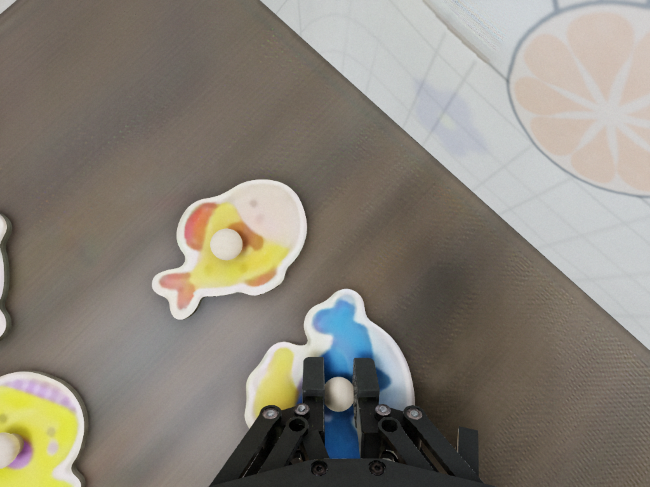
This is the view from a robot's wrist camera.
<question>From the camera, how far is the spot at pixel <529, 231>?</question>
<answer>56.6 centimeters</answer>
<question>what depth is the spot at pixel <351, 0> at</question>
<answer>49.2 centimeters</answer>
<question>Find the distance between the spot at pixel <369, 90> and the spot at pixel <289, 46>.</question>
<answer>44.4 centimeters</answer>
